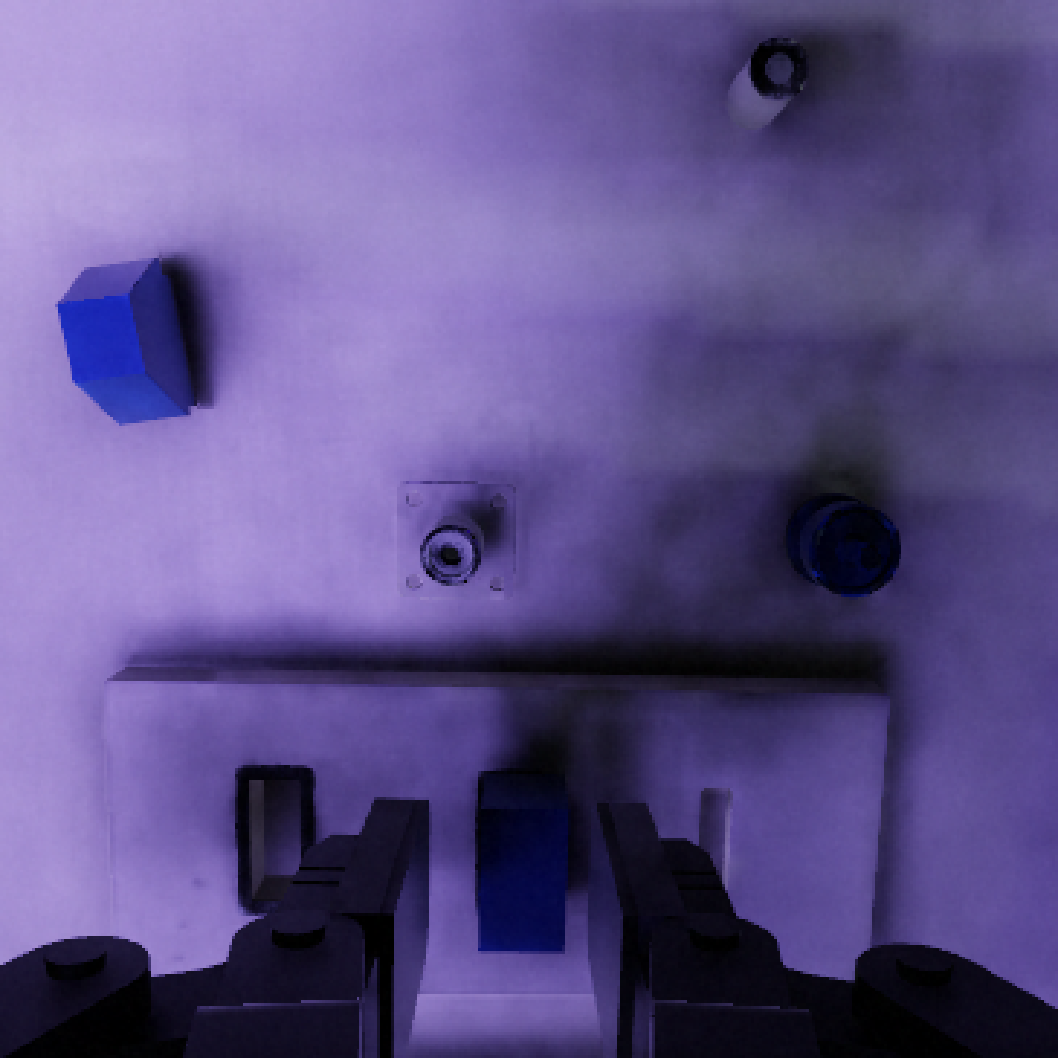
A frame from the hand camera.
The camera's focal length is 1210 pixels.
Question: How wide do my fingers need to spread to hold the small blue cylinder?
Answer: The real-world width of the small blue cylinder is close to 13 millimetres.

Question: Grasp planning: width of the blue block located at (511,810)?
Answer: The blue block located at (511,810) has a width of 12 millimetres.

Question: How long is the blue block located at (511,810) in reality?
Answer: The longest side of the blue block located at (511,810) is approximately 25 millimetres.

